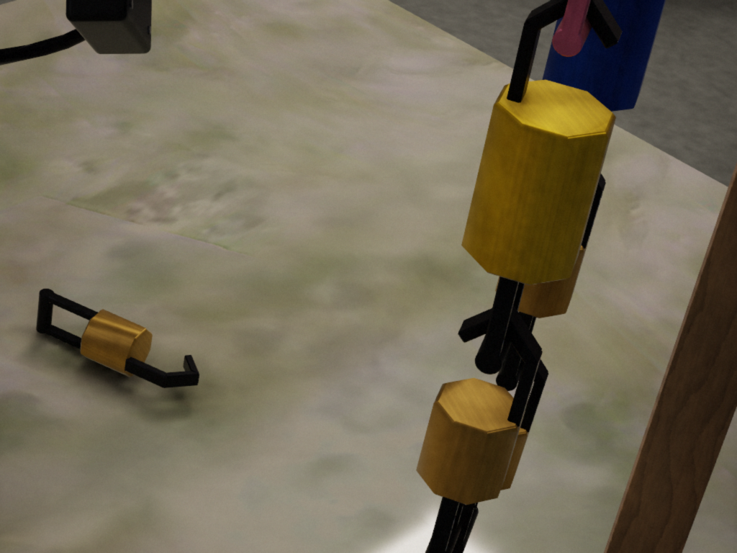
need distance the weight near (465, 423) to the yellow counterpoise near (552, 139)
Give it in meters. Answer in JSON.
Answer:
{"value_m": 0.077}
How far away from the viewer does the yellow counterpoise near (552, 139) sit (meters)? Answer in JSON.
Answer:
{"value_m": 0.354}
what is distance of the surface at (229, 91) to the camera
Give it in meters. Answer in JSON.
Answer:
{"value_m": 0.923}
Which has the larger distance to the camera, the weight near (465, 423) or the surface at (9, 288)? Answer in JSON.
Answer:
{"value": "surface at (9, 288)"}
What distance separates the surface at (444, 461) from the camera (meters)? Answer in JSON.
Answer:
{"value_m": 0.405}
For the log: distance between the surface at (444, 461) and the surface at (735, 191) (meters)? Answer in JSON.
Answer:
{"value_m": 0.089}
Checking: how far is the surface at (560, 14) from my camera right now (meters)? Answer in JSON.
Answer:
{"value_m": 0.350}
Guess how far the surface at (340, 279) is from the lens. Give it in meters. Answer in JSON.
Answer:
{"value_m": 0.800}
